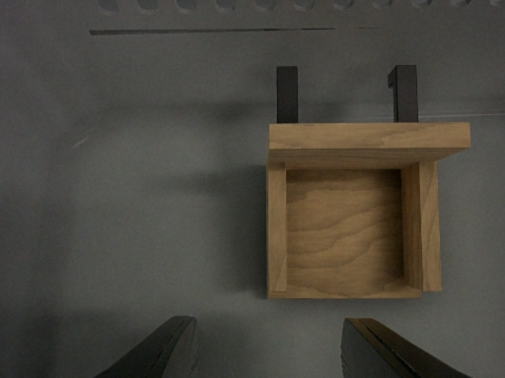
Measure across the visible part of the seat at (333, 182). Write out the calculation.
Physical size: about 4.6 cm
Edge pixels: (266, 182), (437, 182)
Size in the image = 437 - 266 = 171 px
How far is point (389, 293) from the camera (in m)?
0.150
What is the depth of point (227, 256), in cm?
16.3
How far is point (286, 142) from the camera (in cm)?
11.5
